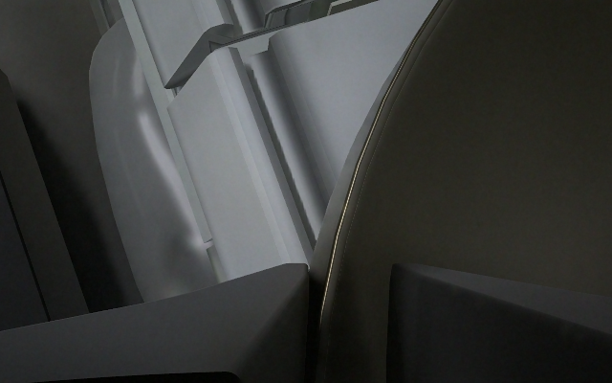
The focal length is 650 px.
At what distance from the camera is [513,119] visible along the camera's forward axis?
0.09 meters

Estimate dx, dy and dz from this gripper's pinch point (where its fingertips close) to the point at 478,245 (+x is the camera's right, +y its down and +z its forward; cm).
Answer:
(1.8, -0.7, 1.7)

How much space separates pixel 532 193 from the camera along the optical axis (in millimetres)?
91

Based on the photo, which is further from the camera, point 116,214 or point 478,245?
point 116,214

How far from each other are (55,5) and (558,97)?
3.505 ft

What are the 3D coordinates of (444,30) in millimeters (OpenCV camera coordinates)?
(13, -16, 63)

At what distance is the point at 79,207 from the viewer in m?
0.97

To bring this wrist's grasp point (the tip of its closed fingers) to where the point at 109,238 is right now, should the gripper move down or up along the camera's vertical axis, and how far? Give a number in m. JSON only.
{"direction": "down", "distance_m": 0.057}

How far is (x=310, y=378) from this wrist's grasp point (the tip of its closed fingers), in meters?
0.03

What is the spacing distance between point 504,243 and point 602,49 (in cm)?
2.9

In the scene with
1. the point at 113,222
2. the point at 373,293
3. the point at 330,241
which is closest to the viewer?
the point at 330,241

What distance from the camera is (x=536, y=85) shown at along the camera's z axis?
3.34 inches

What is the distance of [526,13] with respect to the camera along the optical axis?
0.252 feet

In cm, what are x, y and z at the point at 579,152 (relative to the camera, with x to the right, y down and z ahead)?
(3.9, -0.6, 9.3)

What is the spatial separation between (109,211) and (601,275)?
945 millimetres

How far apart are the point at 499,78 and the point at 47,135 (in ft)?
3.29

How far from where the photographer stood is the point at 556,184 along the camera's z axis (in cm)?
9.2

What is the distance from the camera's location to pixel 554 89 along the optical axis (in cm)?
8.7

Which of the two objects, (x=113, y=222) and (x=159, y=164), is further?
(x=113, y=222)

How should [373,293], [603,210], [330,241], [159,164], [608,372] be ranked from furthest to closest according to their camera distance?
[159,164]
[603,210]
[373,293]
[330,241]
[608,372]

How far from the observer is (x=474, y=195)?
85 millimetres

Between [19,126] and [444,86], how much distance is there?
941 millimetres

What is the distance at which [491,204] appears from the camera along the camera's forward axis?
0.09 m

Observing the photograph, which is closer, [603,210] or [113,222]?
[603,210]

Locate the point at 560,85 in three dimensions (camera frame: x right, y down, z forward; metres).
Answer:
(0.034, -0.014, 0.087)

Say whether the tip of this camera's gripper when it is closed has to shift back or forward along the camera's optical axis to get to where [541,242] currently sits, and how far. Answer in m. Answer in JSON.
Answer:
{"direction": "forward", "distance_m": 0.023}
